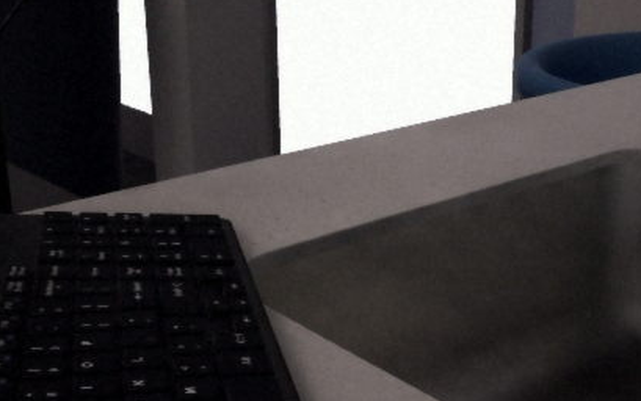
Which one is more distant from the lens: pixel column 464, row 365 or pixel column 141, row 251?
Pixel column 464, row 365.

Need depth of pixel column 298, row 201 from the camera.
~635 millimeters.

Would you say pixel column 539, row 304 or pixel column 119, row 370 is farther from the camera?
Pixel column 539, row 304.

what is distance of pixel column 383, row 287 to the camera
~627 millimeters.

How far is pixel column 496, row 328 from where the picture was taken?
~706 millimeters.

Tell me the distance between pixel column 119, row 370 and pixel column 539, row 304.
~406 millimeters.

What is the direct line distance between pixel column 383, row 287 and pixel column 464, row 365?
~106 millimeters.

